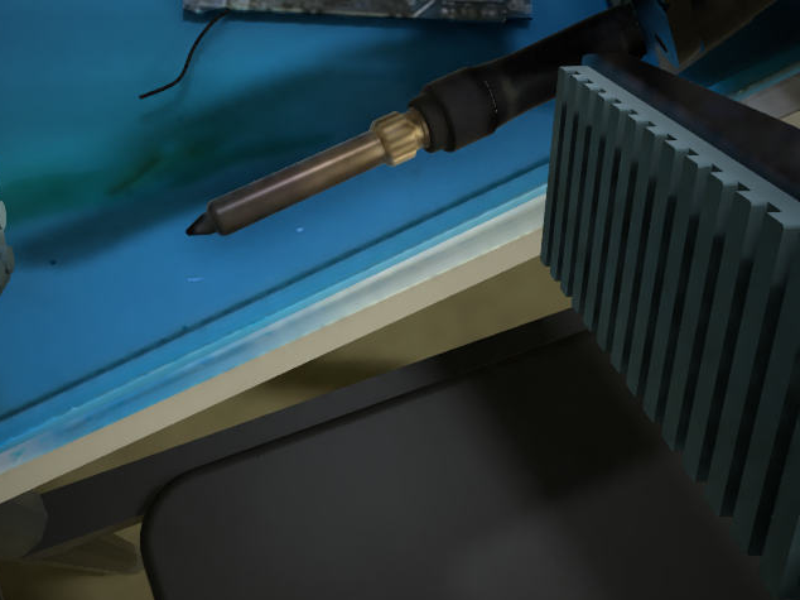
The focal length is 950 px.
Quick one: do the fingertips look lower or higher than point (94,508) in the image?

Higher.

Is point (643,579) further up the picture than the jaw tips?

Nope.

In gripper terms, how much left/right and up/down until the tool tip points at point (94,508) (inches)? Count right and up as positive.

-4.0, -11.2

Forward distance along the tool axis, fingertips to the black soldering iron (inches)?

4.3

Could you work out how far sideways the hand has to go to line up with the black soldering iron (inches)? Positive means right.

1.9

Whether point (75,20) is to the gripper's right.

Nope.

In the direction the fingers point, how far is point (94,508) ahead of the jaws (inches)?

12.7

